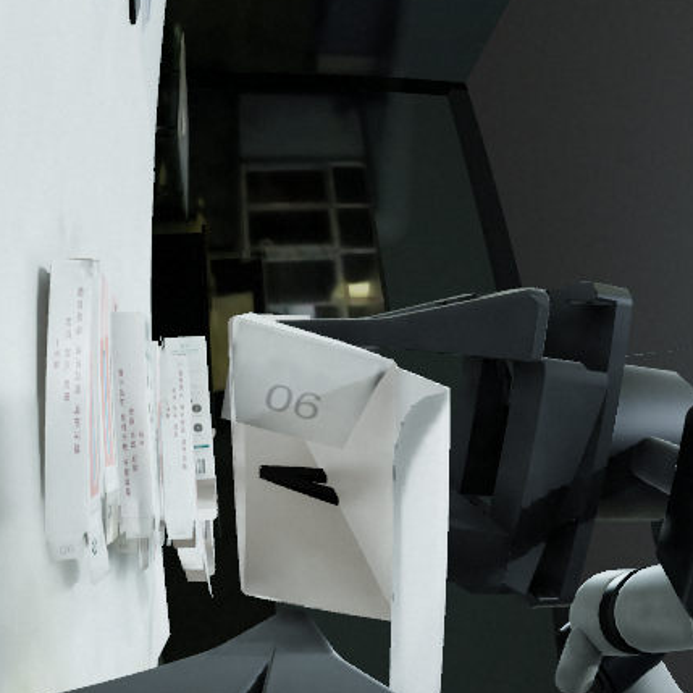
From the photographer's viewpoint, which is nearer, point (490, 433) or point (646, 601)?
point (490, 433)

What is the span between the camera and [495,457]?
0.21 metres

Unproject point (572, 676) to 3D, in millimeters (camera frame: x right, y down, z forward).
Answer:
(183, 270, 414)

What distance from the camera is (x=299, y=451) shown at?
0.760 feet

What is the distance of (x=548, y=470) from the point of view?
0.16 meters

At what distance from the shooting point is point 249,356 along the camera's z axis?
9.7 centimetres

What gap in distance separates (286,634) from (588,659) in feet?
1.39

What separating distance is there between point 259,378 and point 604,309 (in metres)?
0.12

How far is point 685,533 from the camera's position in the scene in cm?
11.0

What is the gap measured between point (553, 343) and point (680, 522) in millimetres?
93

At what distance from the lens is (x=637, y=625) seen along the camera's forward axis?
0.32m

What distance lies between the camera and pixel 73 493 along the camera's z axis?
336mm

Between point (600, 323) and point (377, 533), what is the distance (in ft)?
0.32

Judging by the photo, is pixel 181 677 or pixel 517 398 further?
pixel 517 398

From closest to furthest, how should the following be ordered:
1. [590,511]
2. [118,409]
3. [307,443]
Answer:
1. [590,511]
2. [307,443]
3. [118,409]

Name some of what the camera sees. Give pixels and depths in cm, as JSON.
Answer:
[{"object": "folded box", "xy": [294, 373], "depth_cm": 9.8}]

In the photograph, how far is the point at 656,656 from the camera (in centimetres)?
41.9

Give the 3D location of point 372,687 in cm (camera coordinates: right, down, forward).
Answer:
(0.2, 3.1, 4.8)
